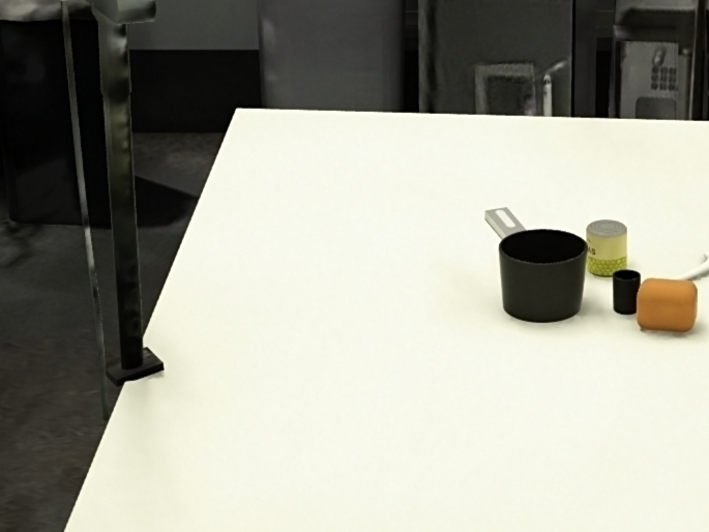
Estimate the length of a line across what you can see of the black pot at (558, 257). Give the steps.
Real span ≈ 9.2 cm
Edge pixels: (500, 270), (587, 252)
Span in pixels = sqrt((587 - 500)^2 + (270 - 252)^2) = 89 px
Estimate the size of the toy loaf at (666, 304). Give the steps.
Real span ≈ 6.2 cm
Edge pixels: (636, 302), (697, 307)
Span in pixels = sqrt((697 - 636)^2 + (307 - 302)^2) = 61 px
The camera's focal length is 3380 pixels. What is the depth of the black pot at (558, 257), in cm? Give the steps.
Depth = focal length * real span / span in pixels = 3380 * 9.2 / 89 = 349.4 cm
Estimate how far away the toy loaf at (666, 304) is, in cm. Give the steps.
Depth = focal length * real span / span in pixels = 3380 * 6.2 / 61 = 343.5 cm
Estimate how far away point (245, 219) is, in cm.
373.8
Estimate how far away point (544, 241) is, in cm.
354.1
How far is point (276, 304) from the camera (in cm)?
352.5
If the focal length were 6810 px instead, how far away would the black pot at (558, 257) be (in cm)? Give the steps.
Depth = focal length * real span / span in pixels = 6810 * 9.2 / 89 = 704.0 cm
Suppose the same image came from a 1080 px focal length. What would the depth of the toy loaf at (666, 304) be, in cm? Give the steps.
Depth = focal length * real span / span in pixels = 1080 * 6.2 / 61 = 109.8 cm
